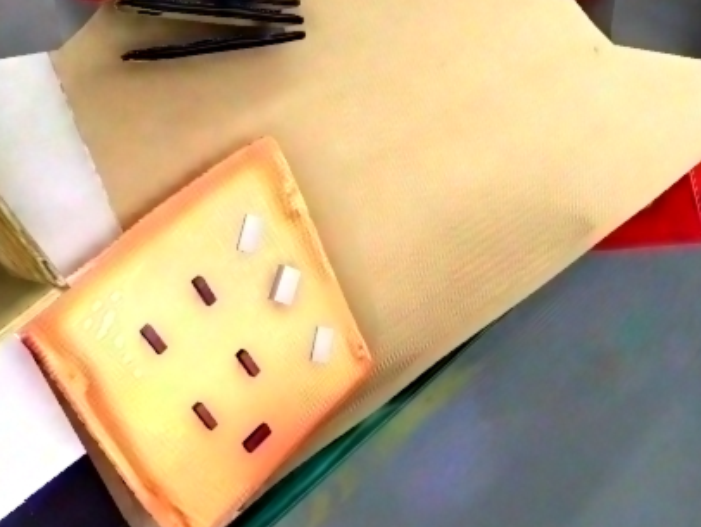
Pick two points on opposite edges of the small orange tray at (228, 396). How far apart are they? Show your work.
Physical size ≈ 14.7 cm
Edge pixels: (95, 440), (329, 264)
Size in the image = √((329 - 95)² + (440 - 264)²) = 293 px
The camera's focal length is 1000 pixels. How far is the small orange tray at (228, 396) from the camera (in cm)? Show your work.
Distance from the camera = focal length · physical size / size in the image = 1000 · 14.7 / 293 = 50.2 cm
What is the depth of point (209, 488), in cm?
49.3
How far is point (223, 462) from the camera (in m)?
0.498
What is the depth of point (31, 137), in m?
0.451
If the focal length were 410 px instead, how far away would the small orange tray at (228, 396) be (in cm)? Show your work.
Distance from the camera = focal length · physical size / size in the image = 410 · 14.7 / 293 = 20.6 cm
